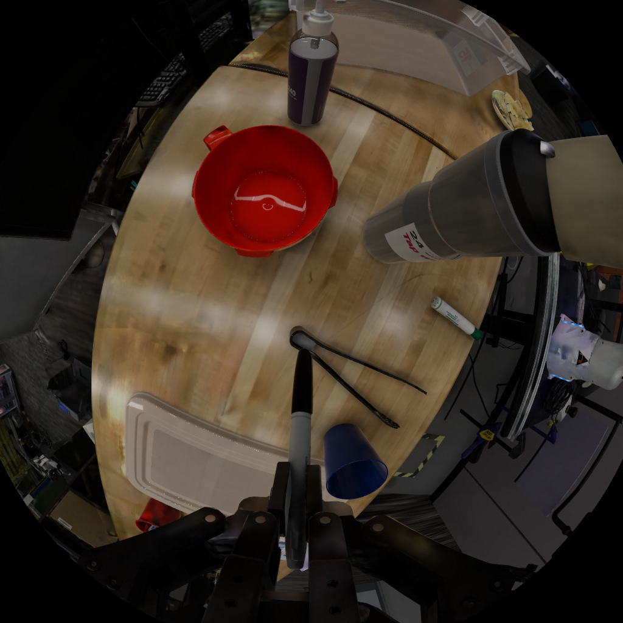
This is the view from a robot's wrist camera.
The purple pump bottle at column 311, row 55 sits 0.126 metres from the camera.
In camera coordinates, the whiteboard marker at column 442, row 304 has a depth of 0.299 metres.
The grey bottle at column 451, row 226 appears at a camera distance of 0.123 metres.
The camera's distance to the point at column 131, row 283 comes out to 0.270 metres.
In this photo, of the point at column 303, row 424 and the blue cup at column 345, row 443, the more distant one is the blue cup at column 345, row 443.
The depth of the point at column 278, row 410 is 0.318 metres.
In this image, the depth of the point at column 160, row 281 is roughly 0.275 metres.
